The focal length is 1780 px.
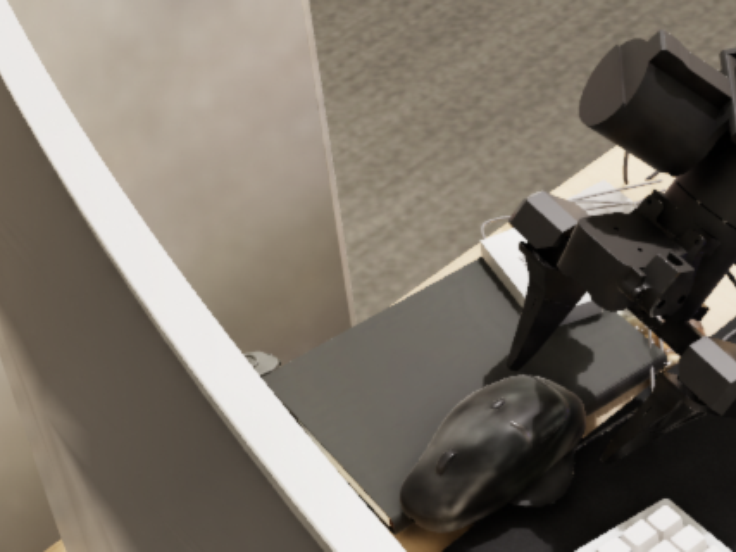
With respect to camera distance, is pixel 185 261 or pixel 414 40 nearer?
pixel 185 261

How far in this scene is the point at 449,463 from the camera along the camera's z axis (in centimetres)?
103.9

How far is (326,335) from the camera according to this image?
1.388m

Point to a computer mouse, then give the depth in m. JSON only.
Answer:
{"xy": [500, 454], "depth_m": 1.030}

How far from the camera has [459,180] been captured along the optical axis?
2.451 meters

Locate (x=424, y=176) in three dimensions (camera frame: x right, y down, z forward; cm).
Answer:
(7.9, -13.7, 246.4)

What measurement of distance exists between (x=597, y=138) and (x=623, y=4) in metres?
0.325

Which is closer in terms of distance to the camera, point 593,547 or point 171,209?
point 593,547

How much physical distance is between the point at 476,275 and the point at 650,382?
142 millimetres

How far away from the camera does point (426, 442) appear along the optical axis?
3.576 feet

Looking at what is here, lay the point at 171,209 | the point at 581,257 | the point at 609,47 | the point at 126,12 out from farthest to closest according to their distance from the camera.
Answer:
the point at 609,47 > the point at 171,209 > the point at 126,12 > the point at 581,257

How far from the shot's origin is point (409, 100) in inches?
102.04

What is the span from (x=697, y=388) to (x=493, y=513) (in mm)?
151

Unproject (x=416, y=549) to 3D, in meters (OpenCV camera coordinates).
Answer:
(0.028, 0.161, 1.052)

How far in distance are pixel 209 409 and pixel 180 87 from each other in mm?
699

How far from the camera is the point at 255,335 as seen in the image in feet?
4.360

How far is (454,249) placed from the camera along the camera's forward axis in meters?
2.351

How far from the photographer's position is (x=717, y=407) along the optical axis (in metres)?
0.984
